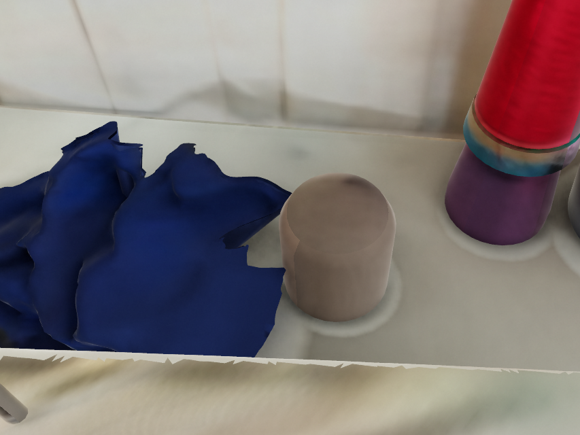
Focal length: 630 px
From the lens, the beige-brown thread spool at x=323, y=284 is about 347 mm away.
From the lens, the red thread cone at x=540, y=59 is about 303 mm away.
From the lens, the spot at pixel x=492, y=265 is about 404 mm away.
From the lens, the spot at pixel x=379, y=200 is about 347 mm away.
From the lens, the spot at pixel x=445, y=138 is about 471 mm away.
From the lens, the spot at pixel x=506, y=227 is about 397 mm away.
